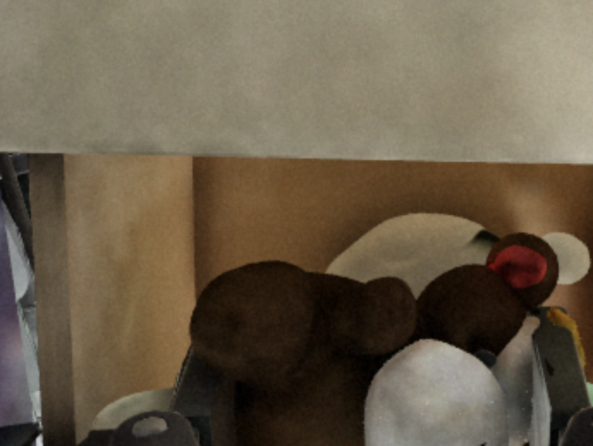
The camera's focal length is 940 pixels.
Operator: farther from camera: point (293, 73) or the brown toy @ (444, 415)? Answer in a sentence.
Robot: Checking point (293, 73) against the brown toy @ (444, 415), the farther from the camera turns out to be the brown toy @ (444, 415).
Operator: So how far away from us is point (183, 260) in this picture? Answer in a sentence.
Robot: Relative to the camera, point (183, 260) sits at a depth of 8.9 inches.
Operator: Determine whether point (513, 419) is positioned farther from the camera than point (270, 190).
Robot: No.
